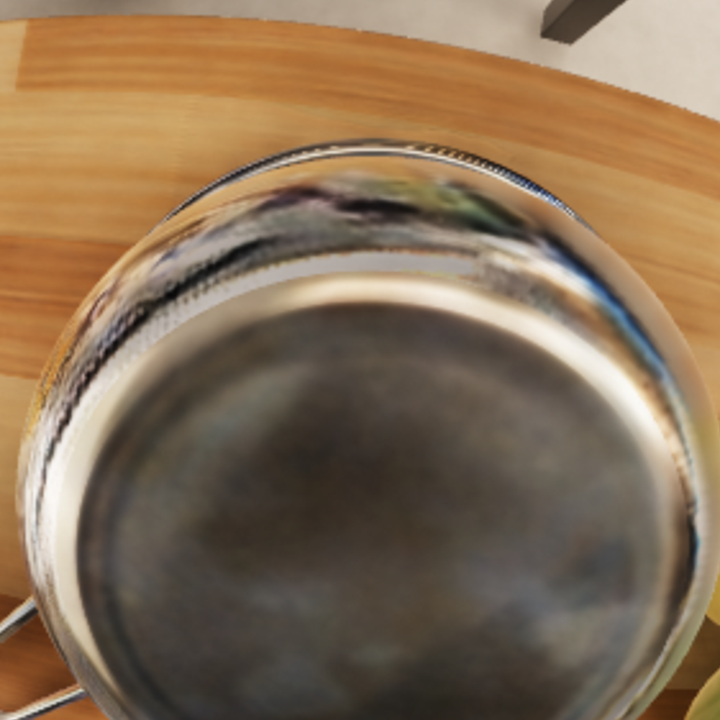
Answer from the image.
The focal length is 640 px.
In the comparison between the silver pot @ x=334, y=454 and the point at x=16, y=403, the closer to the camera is the silver pot @ x=334, y=454.
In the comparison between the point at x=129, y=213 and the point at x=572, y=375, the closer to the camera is the point at x=572, y=375.
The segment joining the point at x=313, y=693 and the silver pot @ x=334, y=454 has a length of 3.7cm.
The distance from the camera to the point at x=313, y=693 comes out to 8.1cm.
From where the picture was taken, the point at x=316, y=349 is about 7.0cm away.
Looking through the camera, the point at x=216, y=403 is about 7.2cm away.
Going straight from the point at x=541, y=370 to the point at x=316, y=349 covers 2.5cm.
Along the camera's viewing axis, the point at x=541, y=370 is 7.0cm out.
